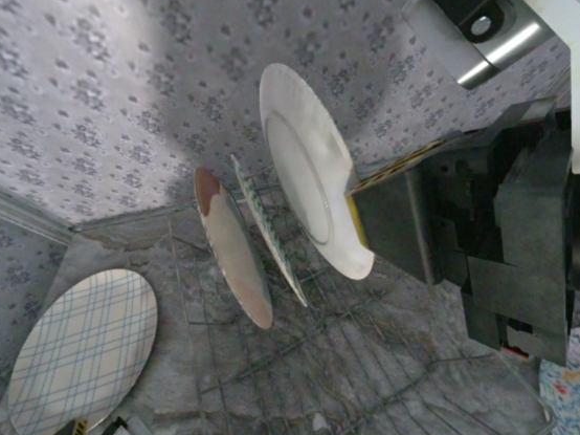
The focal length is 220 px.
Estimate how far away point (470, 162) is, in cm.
7.5
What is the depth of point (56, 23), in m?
0.268
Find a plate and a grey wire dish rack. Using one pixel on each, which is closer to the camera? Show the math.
Plate: pixel (294, 129), depth: about 18.9 cm
Grey wire dish rack: pixel (204, 423), depth: about 24.0 cm
Compare the depths: 18.9 < 24.0
Closer to the camera: plate
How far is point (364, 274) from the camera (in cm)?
19.8
